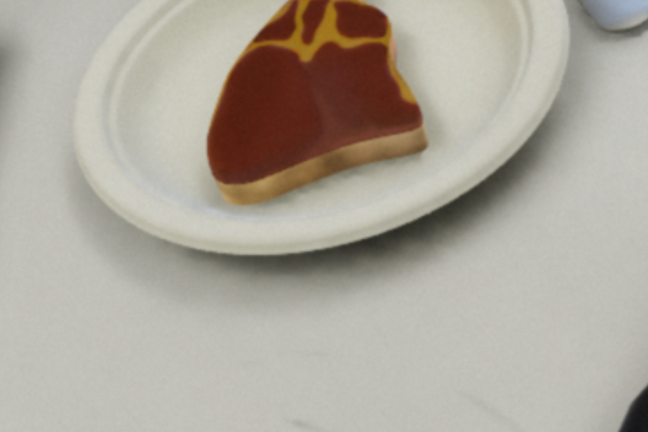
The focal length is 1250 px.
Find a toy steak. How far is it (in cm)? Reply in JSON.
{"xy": [305, 64], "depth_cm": 38.0}
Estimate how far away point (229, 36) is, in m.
0.41
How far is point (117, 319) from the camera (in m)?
0.35
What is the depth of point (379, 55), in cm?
37.5
